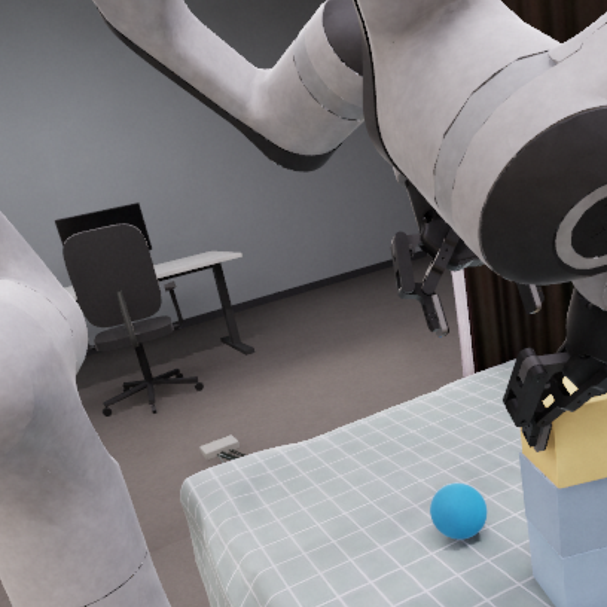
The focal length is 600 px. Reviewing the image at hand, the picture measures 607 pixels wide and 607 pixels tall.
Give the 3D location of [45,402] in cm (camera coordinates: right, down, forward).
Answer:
(-15.9, 6.3, 37.1)

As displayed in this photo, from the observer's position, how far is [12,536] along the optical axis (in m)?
0.415

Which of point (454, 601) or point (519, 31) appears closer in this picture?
point (519, 31)

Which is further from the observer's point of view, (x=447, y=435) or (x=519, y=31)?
(x=447, y=435)

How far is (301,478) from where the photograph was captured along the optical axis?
883 mm

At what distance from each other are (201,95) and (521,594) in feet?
1.863

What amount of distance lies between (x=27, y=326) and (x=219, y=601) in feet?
1.931

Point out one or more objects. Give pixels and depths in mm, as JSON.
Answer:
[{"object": "blue ball", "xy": [453, 516], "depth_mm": 629}, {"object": "blue cube", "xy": [591, 588], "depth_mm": 499}]

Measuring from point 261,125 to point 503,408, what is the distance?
0.618m

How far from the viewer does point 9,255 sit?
460mm

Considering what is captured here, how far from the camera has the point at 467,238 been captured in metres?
0.289

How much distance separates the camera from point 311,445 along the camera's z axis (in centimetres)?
98.7

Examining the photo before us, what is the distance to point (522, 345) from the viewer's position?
121.6 centimetres

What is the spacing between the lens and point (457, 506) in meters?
0.631

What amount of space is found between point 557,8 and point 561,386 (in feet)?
2.970

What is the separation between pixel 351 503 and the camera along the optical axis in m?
0.782

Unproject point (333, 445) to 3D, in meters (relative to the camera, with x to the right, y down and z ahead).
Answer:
(0.050, 0.238, 0.970)
